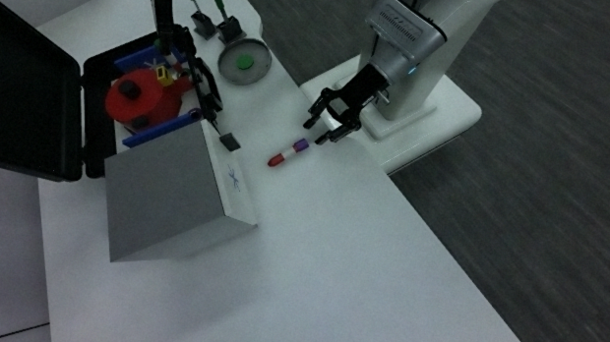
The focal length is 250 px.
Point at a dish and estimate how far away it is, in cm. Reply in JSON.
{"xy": [251, 55], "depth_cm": 57.5}
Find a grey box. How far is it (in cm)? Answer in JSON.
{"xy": [192, 189], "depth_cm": 29.1}
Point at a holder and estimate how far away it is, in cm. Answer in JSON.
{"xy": [237, 32], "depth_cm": 59.7}
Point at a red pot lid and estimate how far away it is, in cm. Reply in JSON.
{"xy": [141, 98], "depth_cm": 44.8}
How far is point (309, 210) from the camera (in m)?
0.420
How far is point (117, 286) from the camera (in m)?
0.418
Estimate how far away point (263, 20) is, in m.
1.678
